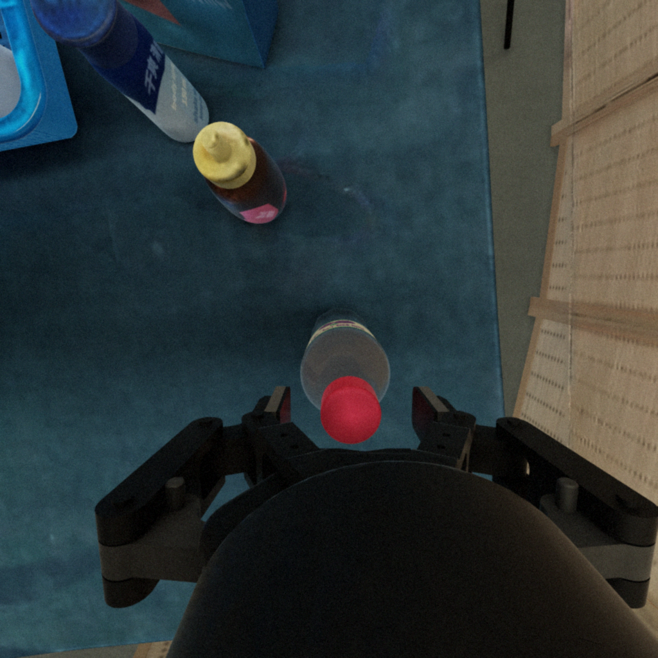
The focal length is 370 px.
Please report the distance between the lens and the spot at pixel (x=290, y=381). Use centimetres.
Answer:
Around 42.8 cm
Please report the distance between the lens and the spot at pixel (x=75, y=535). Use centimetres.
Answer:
Around 46.1 cm
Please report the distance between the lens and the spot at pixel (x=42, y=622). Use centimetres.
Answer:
Around 48.1 cm
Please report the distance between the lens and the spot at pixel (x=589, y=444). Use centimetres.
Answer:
Around 83.1 cm
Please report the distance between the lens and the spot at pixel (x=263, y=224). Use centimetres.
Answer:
Around 40.1 cm
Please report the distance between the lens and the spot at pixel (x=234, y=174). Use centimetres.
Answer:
Around 25.5 cm
